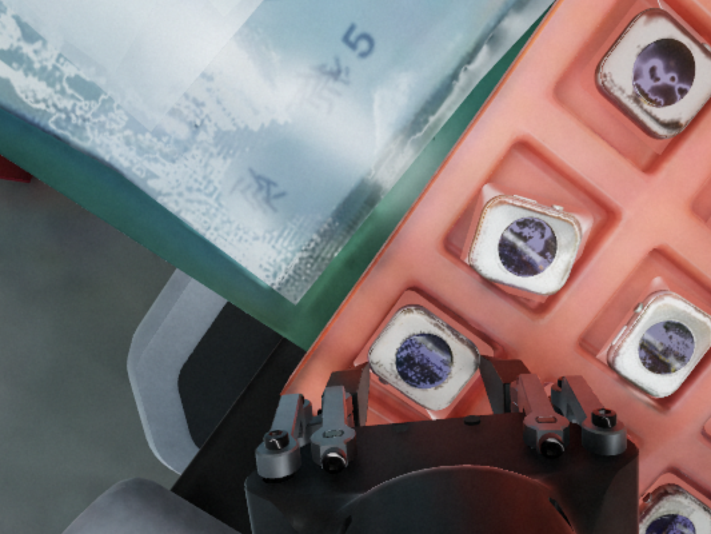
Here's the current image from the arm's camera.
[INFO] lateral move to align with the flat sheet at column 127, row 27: Left: 4.9 inches.
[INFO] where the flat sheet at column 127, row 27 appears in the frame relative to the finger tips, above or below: Above.
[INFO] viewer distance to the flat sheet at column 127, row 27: 8.4 inches.
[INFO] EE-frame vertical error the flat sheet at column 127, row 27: Up: 5.7 inches.
